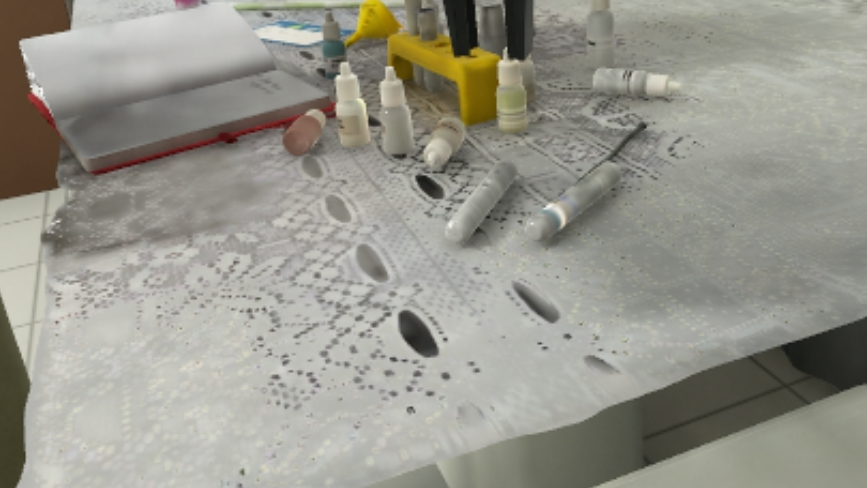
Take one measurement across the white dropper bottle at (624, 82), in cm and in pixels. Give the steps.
Actual span: about 4.7 cm
Edges: (593, 79), (645, 84)
Apparent span = sqrt((645 - 593)^2 + (84 - 79)^2) = 52 px
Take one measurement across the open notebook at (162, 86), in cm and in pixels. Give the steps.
Actual span: about 22.7 cm
Edges: (40, 111), (276, 64)
Apparent span = sqrt((276 - 40)^2 + (111 - 64)^2) = 241 px
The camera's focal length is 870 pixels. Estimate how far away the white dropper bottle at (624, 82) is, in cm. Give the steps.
Distance from the camera = focal length * actual span / apparent span = 870 * 4.7 / 52 = 78.6 cm
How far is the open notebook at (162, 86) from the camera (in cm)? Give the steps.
Distance from the camera = focal length * actual span / apparent span = 870 * 22.7 / 241 = 81.9 cm
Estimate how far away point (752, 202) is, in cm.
55.5
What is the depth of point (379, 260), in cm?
52.0
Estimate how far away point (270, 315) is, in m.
0.471
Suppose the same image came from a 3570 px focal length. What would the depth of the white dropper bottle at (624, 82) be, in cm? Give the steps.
Distance from the camera = focal length * actual span / apparent span = 3570 * 4.7 / 52 = 322.7 cm
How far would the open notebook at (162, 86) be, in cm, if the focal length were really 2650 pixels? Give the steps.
Distance from the camera = focal length * actual span / apparent span = 2650 * 22.7 / 241 = 249.6 cm
